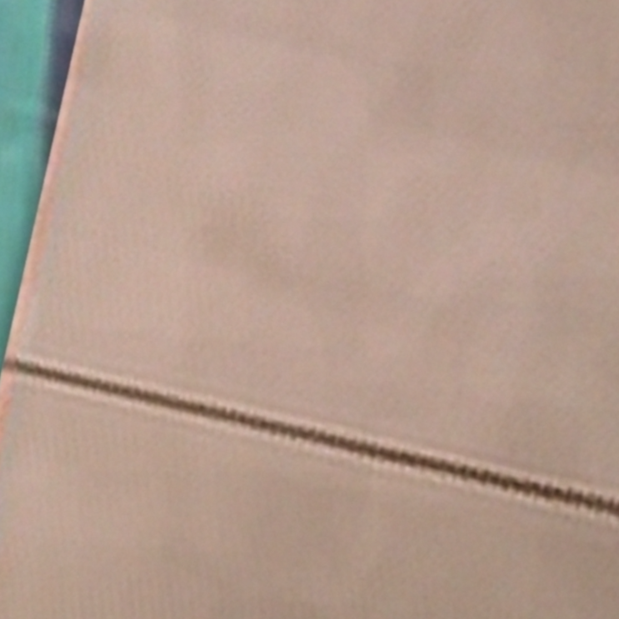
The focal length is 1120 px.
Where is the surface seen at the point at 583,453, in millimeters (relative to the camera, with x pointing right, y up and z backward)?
(42, -22, -175)

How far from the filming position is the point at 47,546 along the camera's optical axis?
0.195m

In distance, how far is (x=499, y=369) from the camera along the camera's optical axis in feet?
0.588

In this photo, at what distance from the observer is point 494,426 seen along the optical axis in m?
0.179

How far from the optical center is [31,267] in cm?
20.0

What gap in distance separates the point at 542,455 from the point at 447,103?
0.192 feet

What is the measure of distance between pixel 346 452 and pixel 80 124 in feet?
0.246

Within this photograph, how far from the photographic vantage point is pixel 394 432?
182 millimetres

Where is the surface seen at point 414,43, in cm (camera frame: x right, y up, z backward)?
(1.7, 4.3, -18.6)

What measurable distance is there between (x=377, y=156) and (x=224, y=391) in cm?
4.7

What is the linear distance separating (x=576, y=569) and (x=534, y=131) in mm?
69

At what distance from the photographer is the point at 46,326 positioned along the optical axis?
0.652 feet

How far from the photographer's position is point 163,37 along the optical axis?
0.197m

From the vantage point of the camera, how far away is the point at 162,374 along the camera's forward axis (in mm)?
193

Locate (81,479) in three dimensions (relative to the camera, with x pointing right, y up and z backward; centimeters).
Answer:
(-4.0, -3.0, -19.5)

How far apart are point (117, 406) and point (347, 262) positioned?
0.048 meters

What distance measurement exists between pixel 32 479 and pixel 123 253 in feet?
0.142

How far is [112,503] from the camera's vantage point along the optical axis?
19.3 cm

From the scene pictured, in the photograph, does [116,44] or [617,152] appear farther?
[116,44]
